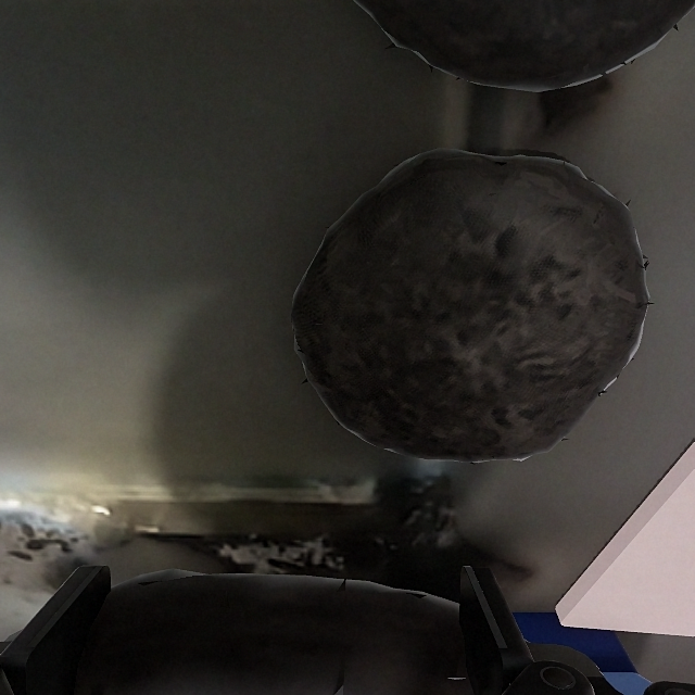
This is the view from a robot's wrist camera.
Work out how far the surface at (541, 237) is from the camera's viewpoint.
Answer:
~29.6 cm.
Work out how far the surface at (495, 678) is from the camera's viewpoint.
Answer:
~10.9 cm.
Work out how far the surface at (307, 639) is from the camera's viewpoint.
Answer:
~12.7 cm.
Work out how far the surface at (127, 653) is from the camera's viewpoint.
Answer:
~12.3 cm.
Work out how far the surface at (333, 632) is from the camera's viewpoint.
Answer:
~13.1 cm.
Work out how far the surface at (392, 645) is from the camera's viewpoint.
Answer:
~13.2 cm.
